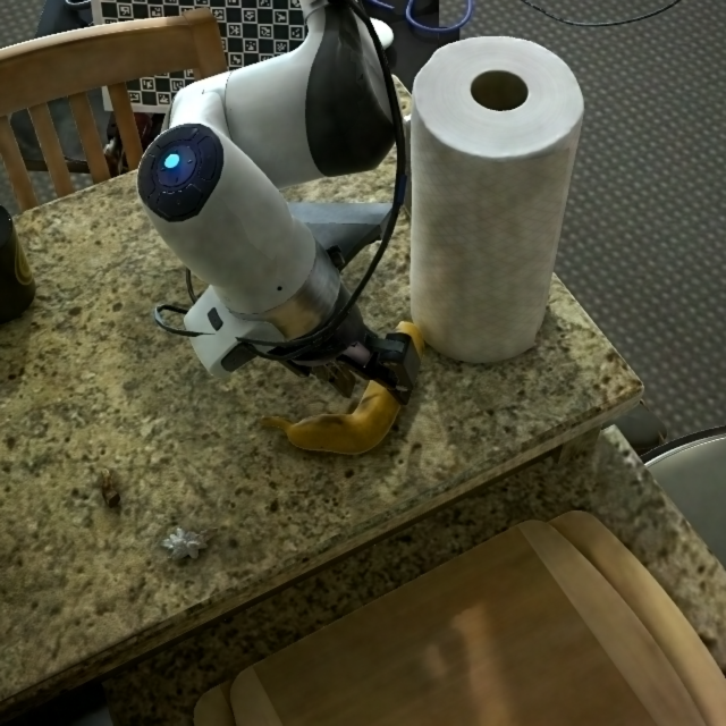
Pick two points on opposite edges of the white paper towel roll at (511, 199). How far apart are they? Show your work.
Physical span ≈ 13.0 cm
Edges: (412, 199), (566, 199)
Span in pixels = 566 − 412 = 154 px
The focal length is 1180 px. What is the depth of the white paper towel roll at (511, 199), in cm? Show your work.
Depth = focal length × physical span / span in pixels = 1180 × 13.0 / 154 = 99.6 cm
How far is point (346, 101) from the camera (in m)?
0.83
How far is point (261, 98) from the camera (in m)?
0.85
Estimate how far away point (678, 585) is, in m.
1.13
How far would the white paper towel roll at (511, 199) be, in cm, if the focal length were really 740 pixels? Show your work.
Depth = focal length × physical span / span in pixels = 740 × 13.0 / 154 = 62.5 cm
